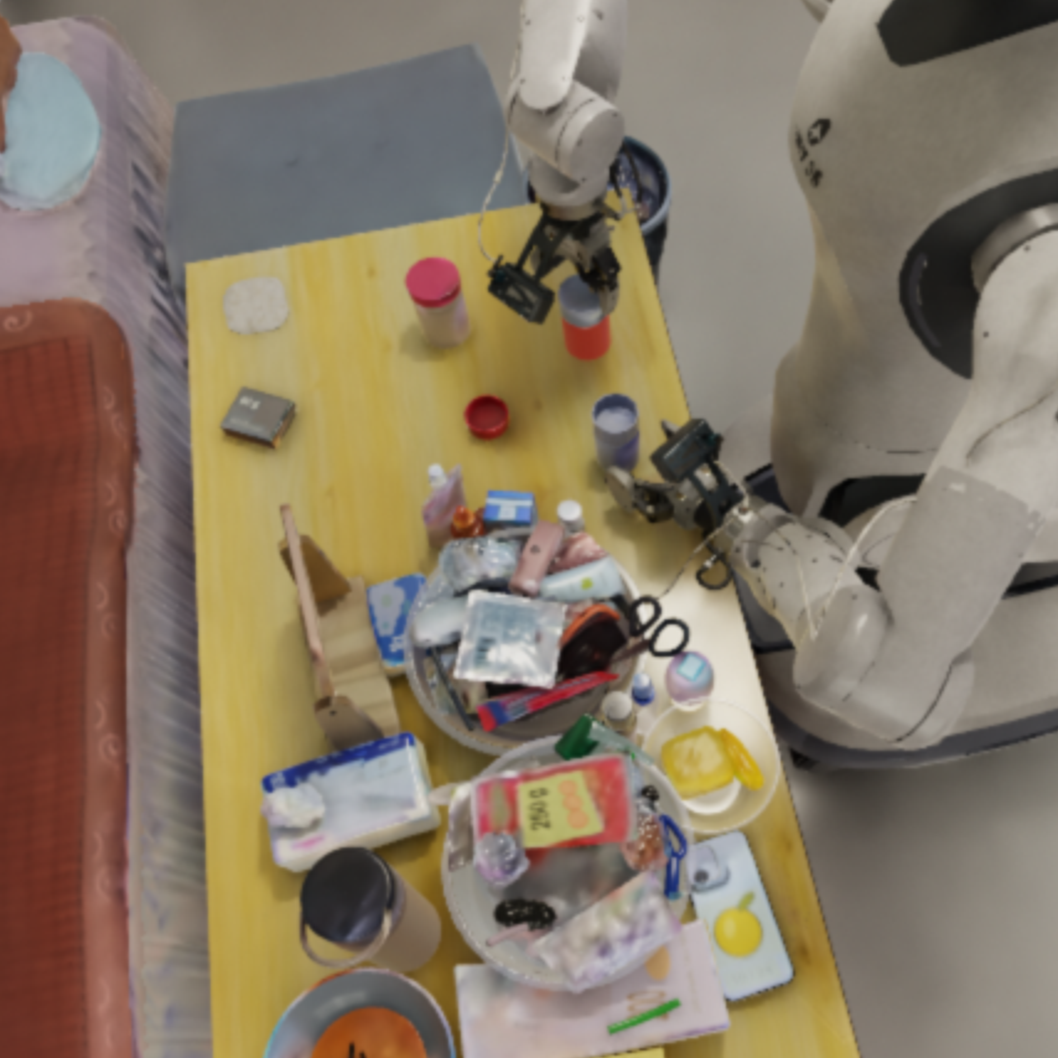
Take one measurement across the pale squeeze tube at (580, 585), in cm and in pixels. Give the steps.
Physical size ≈ 7.2 cm
Opposite edges: (555, 594), (619, 573)
Size in the image = √((619 - 555)² + (594 - 573)²) = 67 px
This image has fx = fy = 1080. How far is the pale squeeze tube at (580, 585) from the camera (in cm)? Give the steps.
Depth = focal length × physical size / size in the image = 1080 × 7.2 / 67 = 116.1 cm
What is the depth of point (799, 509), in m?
1.292
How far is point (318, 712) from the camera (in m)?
1.015
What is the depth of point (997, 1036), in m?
1.607
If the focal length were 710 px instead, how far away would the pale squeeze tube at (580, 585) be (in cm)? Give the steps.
Depth = focal length × physical size / size in the image = 710 × 7.2 / 67 = 76.3 cm
